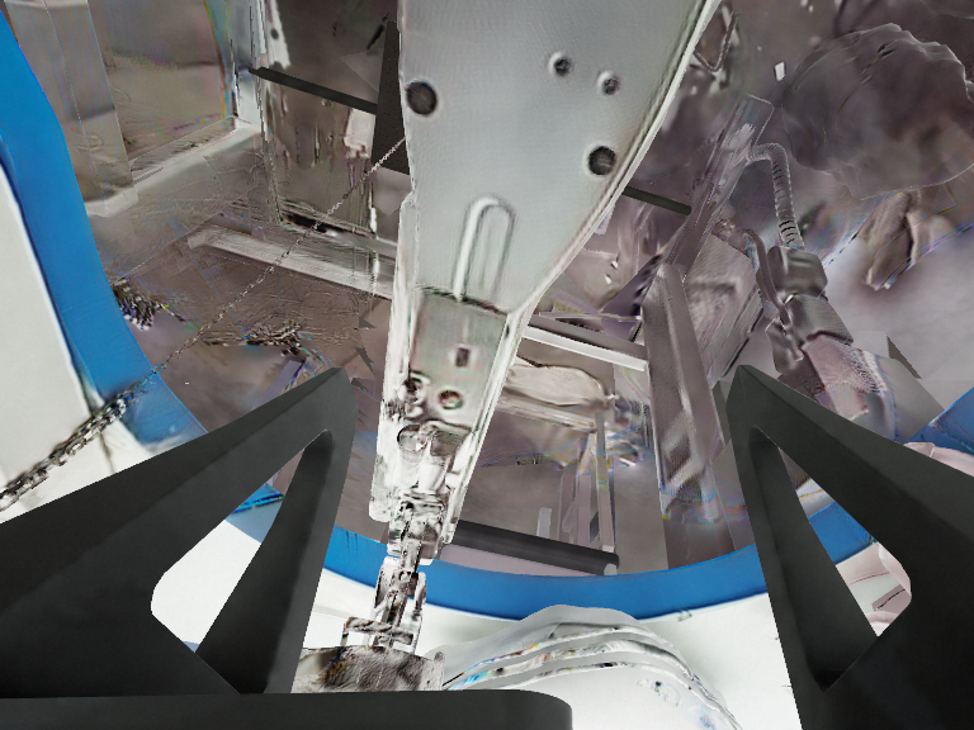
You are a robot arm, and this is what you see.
measured fingertip distance to the white sewing machine at 493,231: 63 mm
the surface at 526,60 axial distance ahead of gripper: 60 mm
nearest fingertip candidate the surface at 469,219 vs the surface at 571,9: the surface at 469,219
